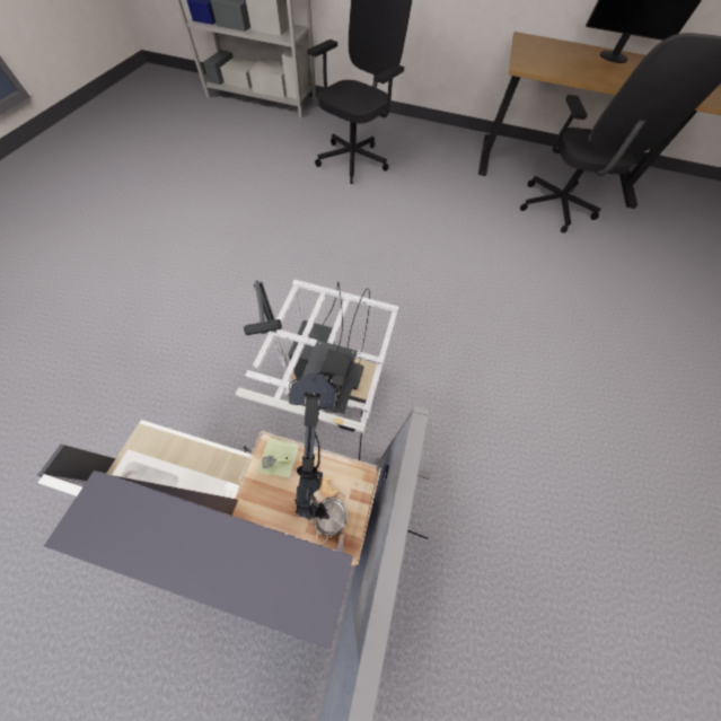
**Figure out the depth difference between the spot at [591, 387] and the closer green cloth at [278, 447]
(in mm) Just the number.**
844

**Compute the depth of the spot at [458, 439] in camera coordinates. (in mm) Just the number.**
1617

**Report the depth value at the silver metal pot at [341, 515]. (in mm) Just the number.**
886

**Is the spot at [623, 697] more distant from the camera than 560 mm? Reply YES or NO.**
YES

**distance camera the spot at [307, 695]
(in mm) Just the number.**
1139

**Which is the more faraway one, the spot at [407, 633] or the spot at [448, 486]?**
spot at [448, 486]

**Quick one: depth of the spot at [195, 639], in mm? Just the number.**
1194

